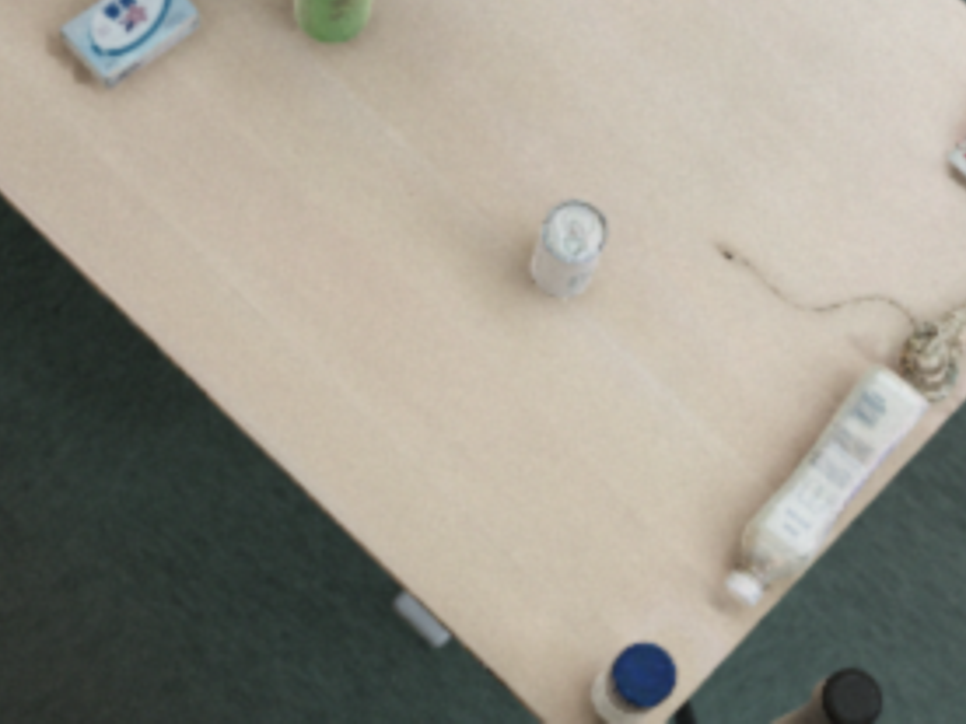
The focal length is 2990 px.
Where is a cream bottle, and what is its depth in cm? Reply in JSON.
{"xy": [876, 389], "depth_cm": 244.1}
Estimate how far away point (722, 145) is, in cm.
255.8
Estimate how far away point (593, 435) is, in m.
2.485
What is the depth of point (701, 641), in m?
2.437
